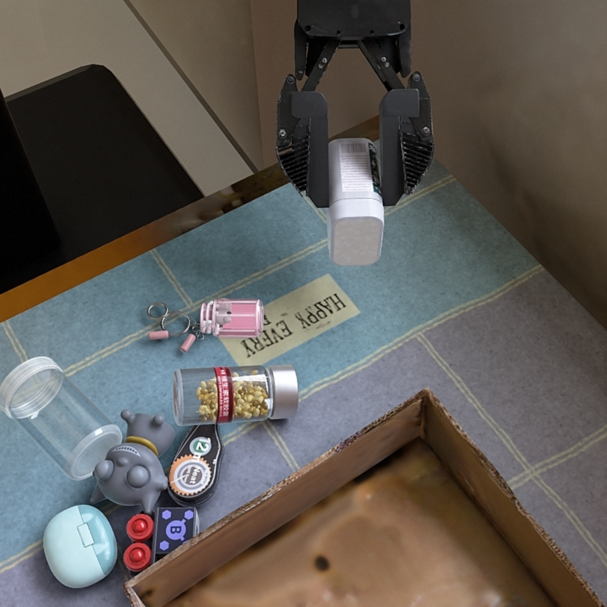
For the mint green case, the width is 0.049 metres.
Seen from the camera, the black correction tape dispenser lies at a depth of 0.648 metres.
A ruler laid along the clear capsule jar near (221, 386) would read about 0.078 metres.
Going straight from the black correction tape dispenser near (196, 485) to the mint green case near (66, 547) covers 0.100 metres.
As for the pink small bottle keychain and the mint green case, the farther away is the pink small bottle keychain.
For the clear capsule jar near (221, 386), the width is 0.043 metres.
